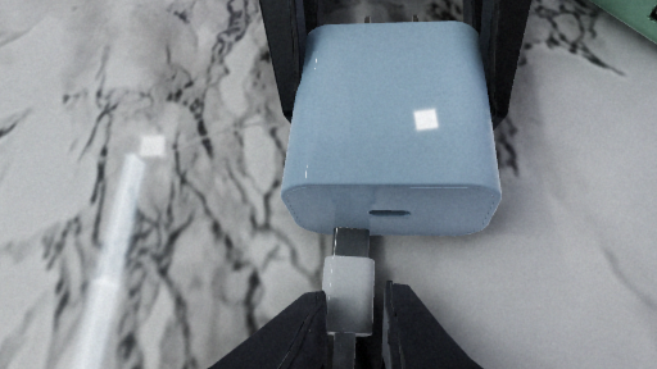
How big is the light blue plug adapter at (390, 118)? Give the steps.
Actual size ~ 4.8 cm
Endpoints: (390, 23), (390, 235)
Size in pixels = 235 - 23 = 212 px
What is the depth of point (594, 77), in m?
0.117
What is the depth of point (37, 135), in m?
0.113
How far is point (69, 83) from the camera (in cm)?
12.1
